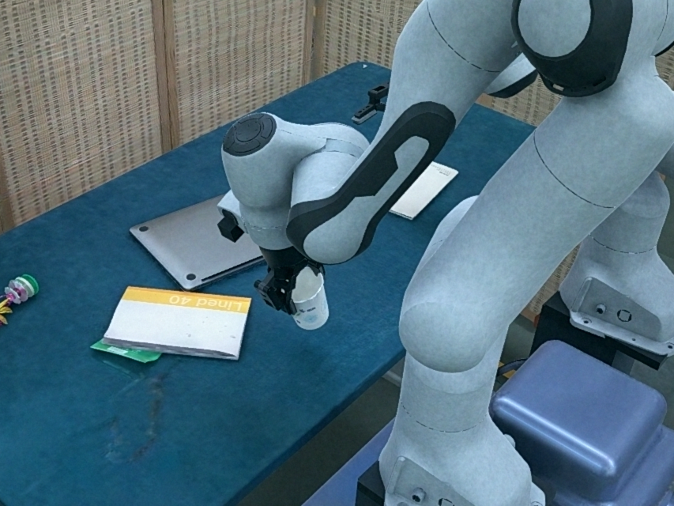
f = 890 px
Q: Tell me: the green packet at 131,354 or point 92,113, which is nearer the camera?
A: the green packet at 131,354
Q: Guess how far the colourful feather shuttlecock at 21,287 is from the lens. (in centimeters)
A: 141 centimetres
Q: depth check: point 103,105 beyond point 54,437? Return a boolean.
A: true
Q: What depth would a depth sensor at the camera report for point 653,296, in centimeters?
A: 140 centimetres
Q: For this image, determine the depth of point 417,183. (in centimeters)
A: 178 centimetres
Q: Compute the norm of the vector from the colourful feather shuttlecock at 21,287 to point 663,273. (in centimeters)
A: 103 centimetres
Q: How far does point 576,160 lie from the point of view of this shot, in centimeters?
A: 82 centimetres
